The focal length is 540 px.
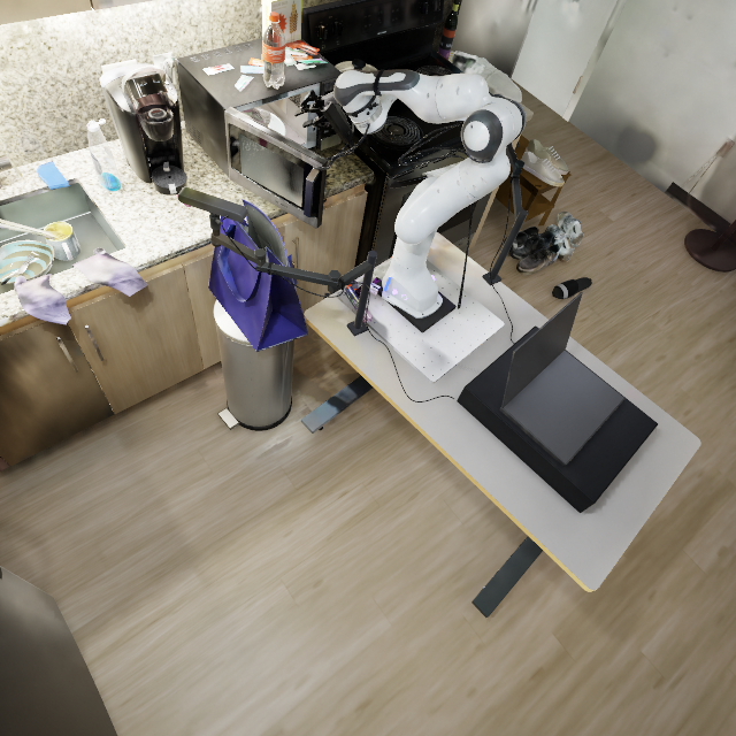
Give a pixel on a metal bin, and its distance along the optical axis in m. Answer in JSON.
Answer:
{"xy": [247, 393], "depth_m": 2.135}

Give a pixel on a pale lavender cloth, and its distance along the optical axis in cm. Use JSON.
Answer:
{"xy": [125, 281], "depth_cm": 167.6}

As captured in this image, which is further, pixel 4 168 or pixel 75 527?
pixel 75 527

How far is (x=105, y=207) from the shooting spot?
1.805 metres

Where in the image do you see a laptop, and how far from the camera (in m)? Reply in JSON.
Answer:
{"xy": [564, 411], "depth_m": 1.616}

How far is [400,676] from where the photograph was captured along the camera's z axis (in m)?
1.945

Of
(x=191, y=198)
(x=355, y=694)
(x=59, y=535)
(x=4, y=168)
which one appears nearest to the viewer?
(x=191, y=198)

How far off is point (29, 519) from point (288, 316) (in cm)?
127.4

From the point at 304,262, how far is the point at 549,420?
121.2cm

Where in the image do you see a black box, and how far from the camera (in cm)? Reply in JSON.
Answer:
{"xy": [487, 401], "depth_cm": 161.6}

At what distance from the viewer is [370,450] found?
2411mm

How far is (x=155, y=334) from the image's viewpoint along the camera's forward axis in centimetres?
202.0

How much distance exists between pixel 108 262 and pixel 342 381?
1198 mm

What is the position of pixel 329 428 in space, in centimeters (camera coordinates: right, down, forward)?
(-17.3, 27.0, 244.0)

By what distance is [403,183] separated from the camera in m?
2.114

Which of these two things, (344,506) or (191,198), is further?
(344,506)

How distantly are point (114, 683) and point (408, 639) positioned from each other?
1.016 meters

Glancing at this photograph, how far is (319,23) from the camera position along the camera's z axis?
2067 millimetres

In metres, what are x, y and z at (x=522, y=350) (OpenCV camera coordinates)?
(0.414, -0.048, 1.459)

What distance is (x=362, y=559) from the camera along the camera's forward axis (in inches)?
84.59

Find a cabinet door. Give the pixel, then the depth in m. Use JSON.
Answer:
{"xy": [158, 357], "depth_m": 2.128}

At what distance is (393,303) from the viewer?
1.841m

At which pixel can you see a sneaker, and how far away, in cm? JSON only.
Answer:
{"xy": [535, 261], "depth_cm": 313.6}
